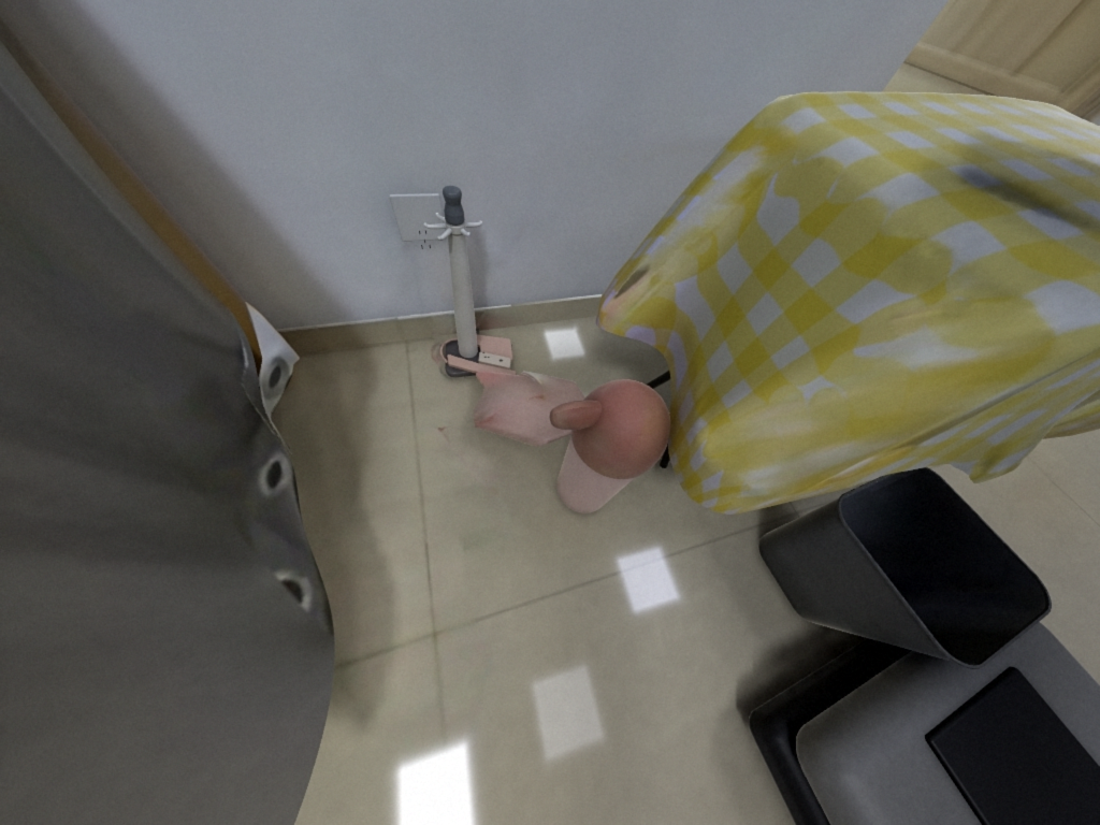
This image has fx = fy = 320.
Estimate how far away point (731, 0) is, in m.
0.494
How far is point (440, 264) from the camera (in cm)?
72.3
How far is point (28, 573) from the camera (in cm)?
24.9
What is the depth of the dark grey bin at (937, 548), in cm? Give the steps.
Actual span ≈ 28.0 cm
Edge pixels: (846, 632), (973, 509)
Span in pixels = √((973 − 846)² + (632 − 509)²) = 177 px
Distance from the camera = focal length × actual span ÷ span in pixels = 320 × 28.0 ÷ 177 = 50.6 cm
